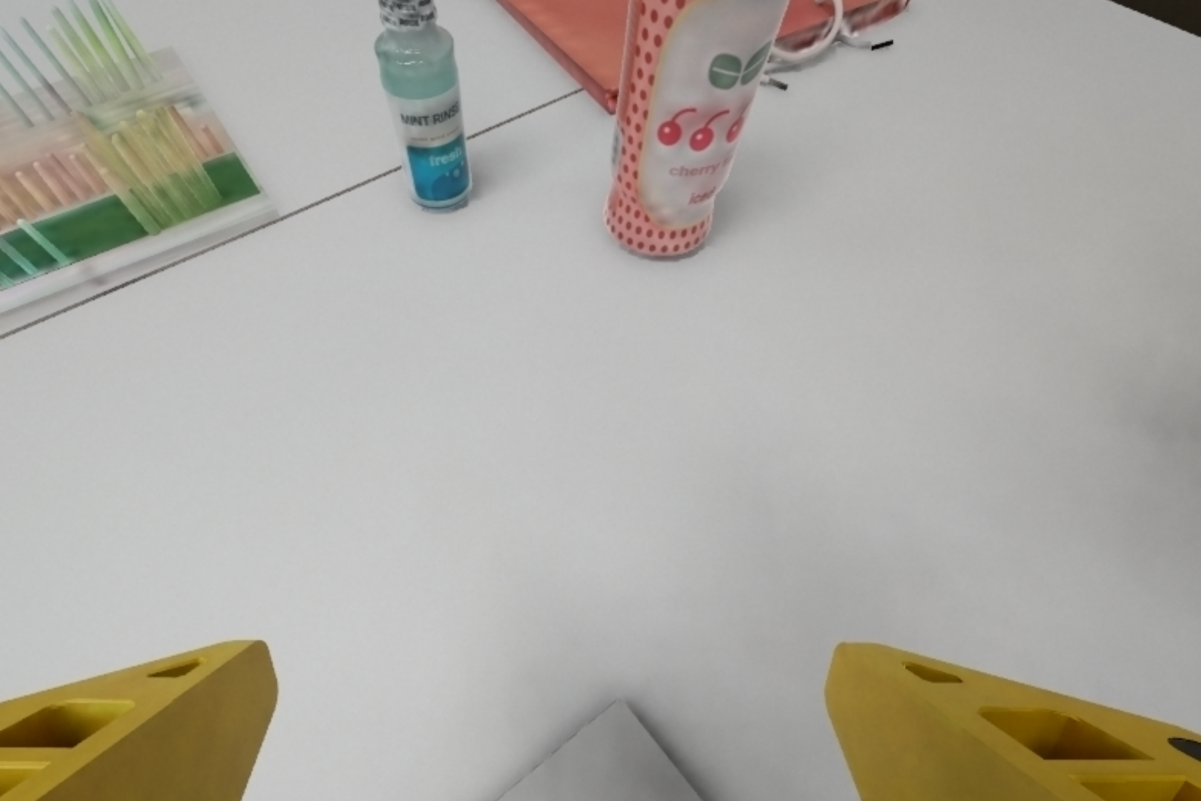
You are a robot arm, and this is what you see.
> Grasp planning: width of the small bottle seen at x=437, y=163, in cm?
Around 3.8 cm
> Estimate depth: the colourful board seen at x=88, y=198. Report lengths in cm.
Around 33.8 cm
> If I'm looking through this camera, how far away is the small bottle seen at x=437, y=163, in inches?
Around 12.3 in
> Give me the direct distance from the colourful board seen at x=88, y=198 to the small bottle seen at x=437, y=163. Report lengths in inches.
Around 8.7 in
